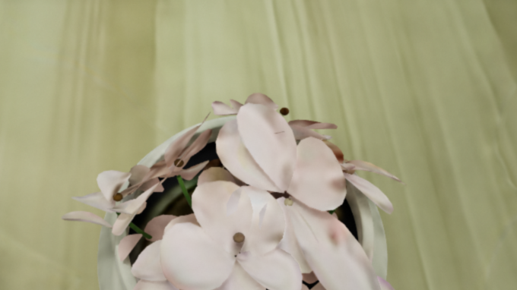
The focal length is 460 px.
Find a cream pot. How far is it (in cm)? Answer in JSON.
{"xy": [241, 243], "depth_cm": 11.7}
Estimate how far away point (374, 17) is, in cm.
31.6
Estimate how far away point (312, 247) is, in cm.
12.0
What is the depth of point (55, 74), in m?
0.294
